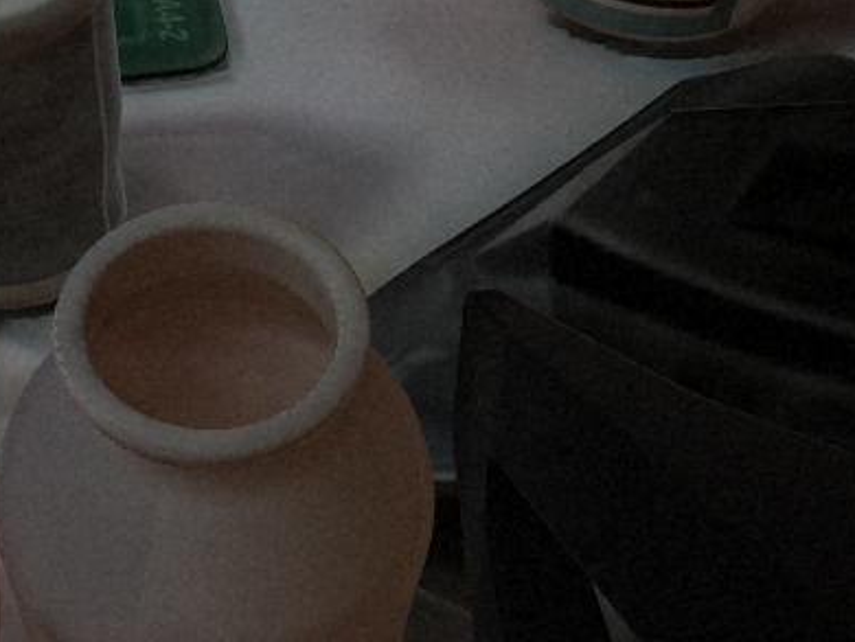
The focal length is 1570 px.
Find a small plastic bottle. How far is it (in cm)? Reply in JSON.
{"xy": [204, 432], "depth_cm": 11.9}
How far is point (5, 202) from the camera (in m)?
0.212
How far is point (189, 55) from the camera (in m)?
0.263
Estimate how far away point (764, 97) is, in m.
0.224
